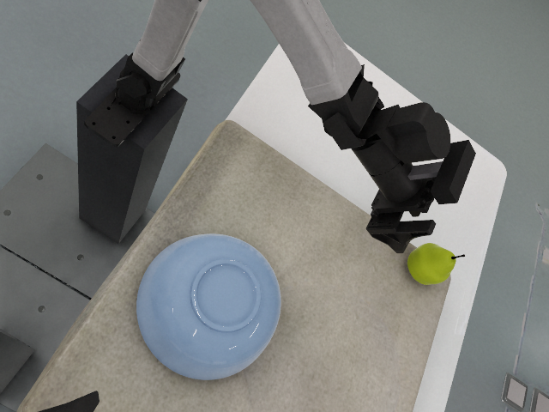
Q: The green pear at (437,267): less than 0.44 meters from camera?
A: No
Q: The surface at (190,183): less than 2 meters from camera?
A: Yes
Q: The surface at (546,365): less than 3 meters from camera?
A: Yes
